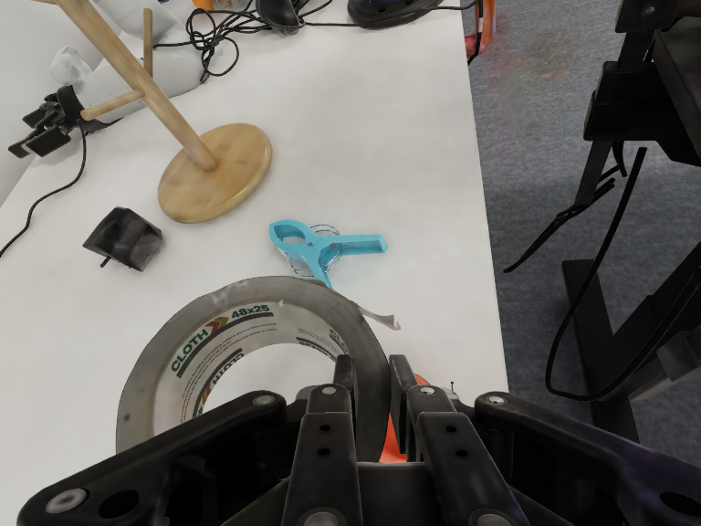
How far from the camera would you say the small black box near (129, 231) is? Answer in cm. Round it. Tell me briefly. It's about 41 centimeters away.
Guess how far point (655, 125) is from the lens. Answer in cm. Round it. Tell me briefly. It's roughly 35 centimeters from the lens.
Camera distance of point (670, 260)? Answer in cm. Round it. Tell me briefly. Maybe 96 centimeters.
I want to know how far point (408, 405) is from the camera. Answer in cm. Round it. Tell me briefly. I'd say 11 centimeters.
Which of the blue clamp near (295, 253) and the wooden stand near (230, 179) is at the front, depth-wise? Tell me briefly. The blue clamp, it seems.
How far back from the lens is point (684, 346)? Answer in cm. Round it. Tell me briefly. The depth is 24 centimeters.
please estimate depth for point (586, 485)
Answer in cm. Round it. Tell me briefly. Maybe 9 centimeters.
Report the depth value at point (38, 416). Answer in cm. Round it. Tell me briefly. Roughly 38 centimeters.
